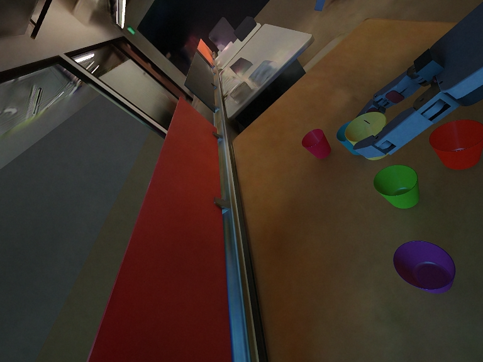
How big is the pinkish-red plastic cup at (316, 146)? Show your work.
Actual size ≈ 10.2 cm
Endpoints: (309, 131), (322, 158)
Apparent size = √((322 - 309)² + (158 - 131)²) = 30 px
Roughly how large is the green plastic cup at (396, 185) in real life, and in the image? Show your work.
Actual size ≈ 9.7 cm
Endpoints: (396, 164), (396, 207)
Apparent size = 207 - 164 = 43 px
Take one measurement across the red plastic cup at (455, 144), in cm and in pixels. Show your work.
Actual size ≈ 10.2 cm
Endpoints: (455, 120), (455, 169)
Apparent size = 169 - 120 = 49 px
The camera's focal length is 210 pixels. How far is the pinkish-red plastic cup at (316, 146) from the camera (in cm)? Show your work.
Distance from the camera = focal length × actual size / apparent size = 210 × 10.2 / 30 = 71.4 cm
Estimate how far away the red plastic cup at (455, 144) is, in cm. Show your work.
Distance from the camera = focal length × actual size / apparent size = 210 × 10.2 / 49 = 43.7 cm
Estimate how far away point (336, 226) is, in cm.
56.1
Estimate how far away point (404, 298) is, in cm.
39.5
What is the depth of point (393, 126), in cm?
33.8
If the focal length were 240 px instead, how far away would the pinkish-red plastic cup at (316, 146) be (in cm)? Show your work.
Distance from the camera = focal length × actual size / apparent size = 240 × 10.2 / 30 = 81.6 cm
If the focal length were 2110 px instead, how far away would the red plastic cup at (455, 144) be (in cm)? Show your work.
Distance from the camera = focal length × actual size / apparent size = 2110 × 10.2 / 49 = 439.2 cm
